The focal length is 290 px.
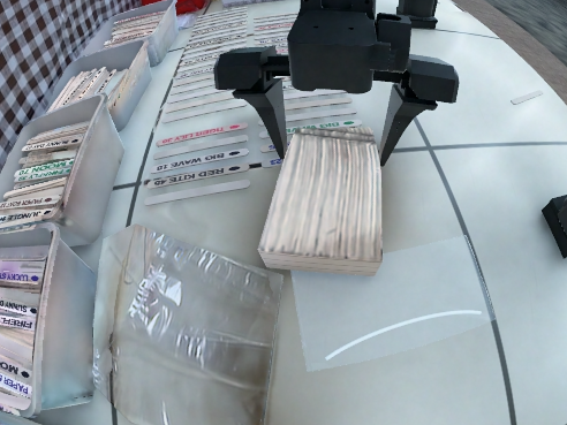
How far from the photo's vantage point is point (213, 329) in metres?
0.207

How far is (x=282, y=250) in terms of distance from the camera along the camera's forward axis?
0.646 feet

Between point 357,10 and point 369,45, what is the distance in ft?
0.184

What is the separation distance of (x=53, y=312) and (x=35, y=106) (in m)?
0.322

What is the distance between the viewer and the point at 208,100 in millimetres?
347

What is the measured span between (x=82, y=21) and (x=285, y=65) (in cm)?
46.9

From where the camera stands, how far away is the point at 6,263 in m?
0.196

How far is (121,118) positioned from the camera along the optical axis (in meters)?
0.333

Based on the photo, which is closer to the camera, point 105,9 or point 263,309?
point 263,309

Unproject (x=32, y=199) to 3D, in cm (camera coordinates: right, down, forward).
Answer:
(-25.6, -1.1, 22.0)

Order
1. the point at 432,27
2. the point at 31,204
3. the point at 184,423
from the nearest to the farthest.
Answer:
1. the point at 184,423
2. the point at 31,204
3. the point at 432,27

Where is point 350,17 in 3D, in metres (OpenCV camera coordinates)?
(0.039, -0.120, 0.147)

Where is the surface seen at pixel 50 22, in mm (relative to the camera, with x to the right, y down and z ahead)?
(-368, -283, 278)

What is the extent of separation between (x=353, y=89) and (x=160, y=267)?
20.6cm

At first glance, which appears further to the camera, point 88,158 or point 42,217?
point 88,158

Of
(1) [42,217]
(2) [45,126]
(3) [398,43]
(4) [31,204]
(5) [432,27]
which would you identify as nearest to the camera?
(3) [398,43]

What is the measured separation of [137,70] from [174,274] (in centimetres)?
30.5

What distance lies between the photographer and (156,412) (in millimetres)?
175

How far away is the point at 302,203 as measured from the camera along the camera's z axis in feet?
0.703

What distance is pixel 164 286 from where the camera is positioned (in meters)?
0.228

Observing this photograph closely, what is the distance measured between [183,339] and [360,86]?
21.4 cm

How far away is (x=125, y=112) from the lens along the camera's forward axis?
33.9cm

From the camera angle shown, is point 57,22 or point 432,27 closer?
point 57,22
